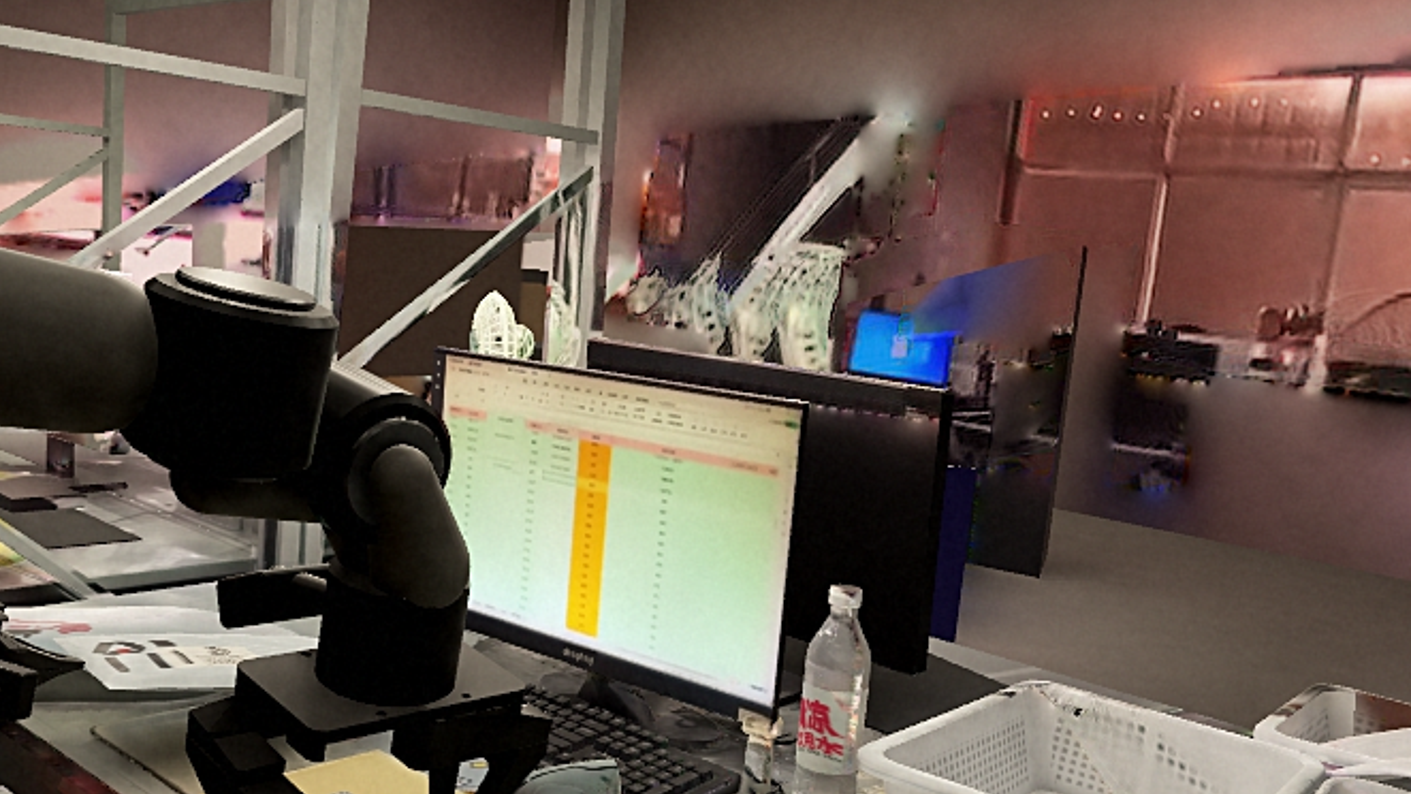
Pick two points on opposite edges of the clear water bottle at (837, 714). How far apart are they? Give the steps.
True size ~ 6.1 cm
Endpoints: (800, 710), (864, 717)
Apparent size = sqrt((864 - 800)**2 + (717 - 710)**2) = 64 px
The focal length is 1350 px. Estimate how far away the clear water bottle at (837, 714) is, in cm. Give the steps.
Depth = focal length * true size / apparent size = 1350 * 6.1 / 64 = 128.7 cm
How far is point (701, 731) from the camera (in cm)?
150.9
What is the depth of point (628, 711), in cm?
152.6
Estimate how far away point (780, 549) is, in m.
1.325
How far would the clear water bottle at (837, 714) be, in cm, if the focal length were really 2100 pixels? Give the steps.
Depth = focal length * true size / apparent size = 2100 * 6.1 / 64 = 200.2 cm
